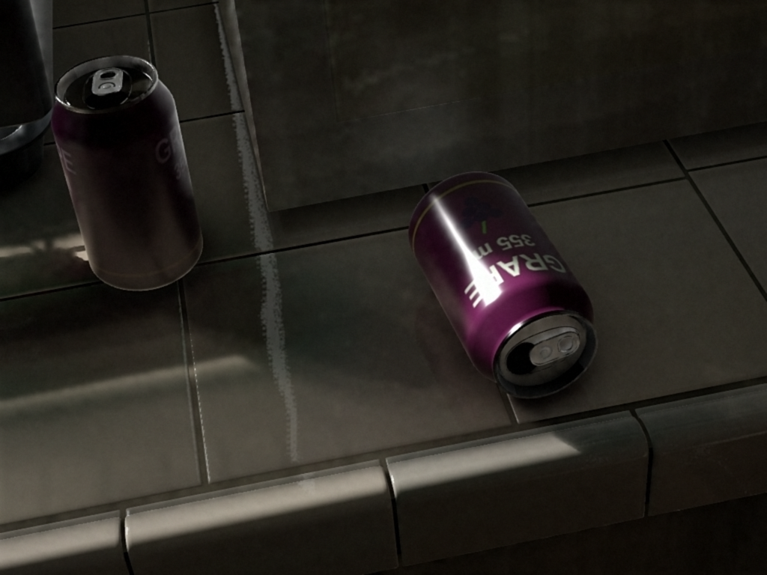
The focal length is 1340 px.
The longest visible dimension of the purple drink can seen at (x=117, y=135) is 130 mm.
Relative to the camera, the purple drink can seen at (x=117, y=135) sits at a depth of 687 mm.
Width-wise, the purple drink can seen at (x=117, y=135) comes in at 65 mm.
